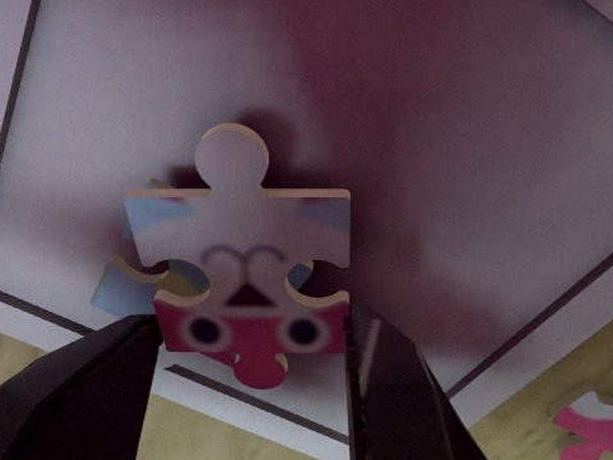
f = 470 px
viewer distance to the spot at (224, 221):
6.5 cm
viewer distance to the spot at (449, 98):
6.4 cm
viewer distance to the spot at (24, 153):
7.5 cm
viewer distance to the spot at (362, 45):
6.1 cm
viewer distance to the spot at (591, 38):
5.8 cm
